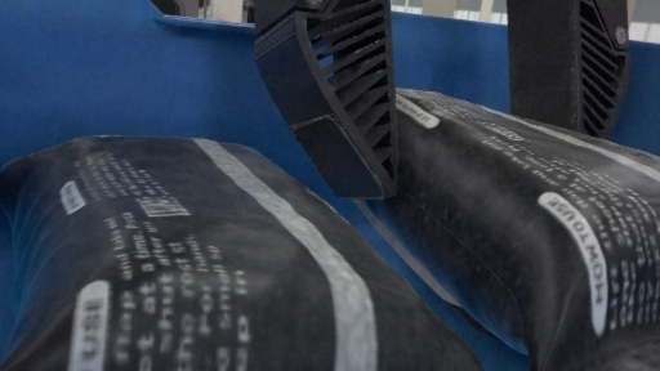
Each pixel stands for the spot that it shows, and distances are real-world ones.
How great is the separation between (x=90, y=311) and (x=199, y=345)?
1.4 centimetres

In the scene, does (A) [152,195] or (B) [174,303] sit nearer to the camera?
(B) [174,303]

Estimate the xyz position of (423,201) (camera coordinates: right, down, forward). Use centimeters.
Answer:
(2.0, 0.3, 12.1)

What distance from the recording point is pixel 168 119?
176mm

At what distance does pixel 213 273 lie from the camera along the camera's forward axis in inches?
3.03

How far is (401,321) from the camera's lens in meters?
0.088

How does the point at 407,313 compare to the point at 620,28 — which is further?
the point at 620,28

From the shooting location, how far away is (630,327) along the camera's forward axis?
93 mm

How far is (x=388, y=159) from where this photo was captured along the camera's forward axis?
130 millimetres

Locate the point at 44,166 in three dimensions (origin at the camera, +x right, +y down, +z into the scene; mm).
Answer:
(-68, -4, 134)

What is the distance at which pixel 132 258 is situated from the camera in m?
0.076

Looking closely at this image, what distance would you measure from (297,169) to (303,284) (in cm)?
11.8

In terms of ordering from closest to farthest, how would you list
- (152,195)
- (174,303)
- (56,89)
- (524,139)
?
(174,303)
(152,195)
(524,139)
(56,89)

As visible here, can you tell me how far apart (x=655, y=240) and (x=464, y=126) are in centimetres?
4.5

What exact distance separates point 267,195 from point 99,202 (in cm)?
3.3

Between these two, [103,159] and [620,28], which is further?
[620,28]

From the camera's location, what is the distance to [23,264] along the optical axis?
0.352ft

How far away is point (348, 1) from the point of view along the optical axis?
13.0cm

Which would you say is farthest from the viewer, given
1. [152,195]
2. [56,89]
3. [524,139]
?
[56,89]

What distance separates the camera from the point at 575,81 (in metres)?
0.160

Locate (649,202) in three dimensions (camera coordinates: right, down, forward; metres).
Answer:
(0.059, 0.003, 0.103)

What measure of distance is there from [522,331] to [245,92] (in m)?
0.127

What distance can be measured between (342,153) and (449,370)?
5.8 cm
